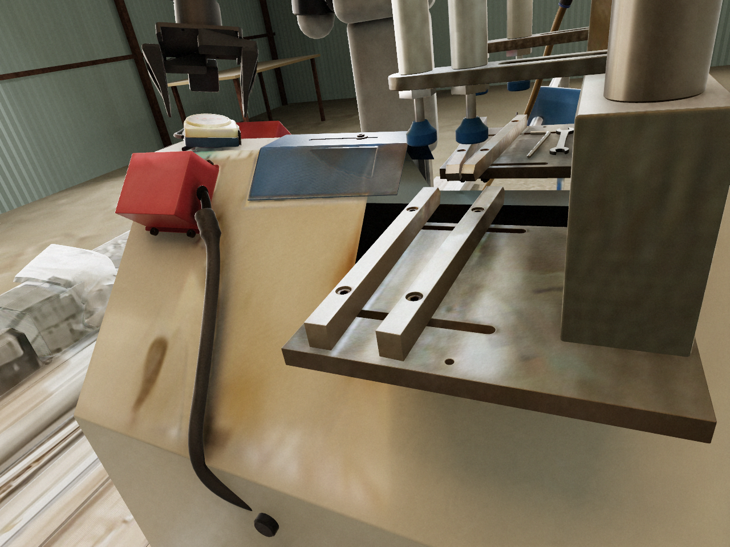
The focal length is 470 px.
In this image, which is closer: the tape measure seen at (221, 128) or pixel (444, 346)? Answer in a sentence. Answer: Comparing the tape measure seen at (221, 128) and pixel (444, 346), the smaller distance from the camera belongs to pixel (444, 346).
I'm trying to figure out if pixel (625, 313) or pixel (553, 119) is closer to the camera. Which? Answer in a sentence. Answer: Comparing how far pixel (625, 313) and pixel (553, 119) are from the camera, the nearer is pixel (625, 313).
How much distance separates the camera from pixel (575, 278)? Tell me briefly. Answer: The photo places pixel (575, 278) at a depth of 254mm.
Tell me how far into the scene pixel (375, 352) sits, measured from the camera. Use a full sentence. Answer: The distance from the camera to pixel (375, 352) comes out to 291mm.
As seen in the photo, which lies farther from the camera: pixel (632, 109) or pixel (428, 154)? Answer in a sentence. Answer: As for pixel (632, 109) and pixel (428, 154), the farther away is pixel (428, 154).
